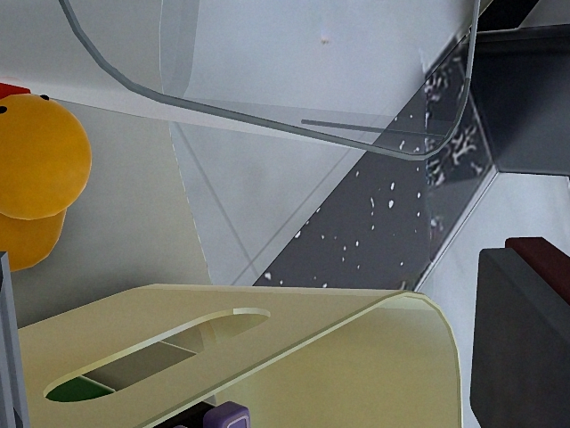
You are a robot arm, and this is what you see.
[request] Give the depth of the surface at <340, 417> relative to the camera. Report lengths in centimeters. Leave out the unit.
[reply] 24.4
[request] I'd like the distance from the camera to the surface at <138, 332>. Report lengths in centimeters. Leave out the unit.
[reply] 18.7
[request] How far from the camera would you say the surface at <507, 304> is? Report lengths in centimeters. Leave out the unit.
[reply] 6.7
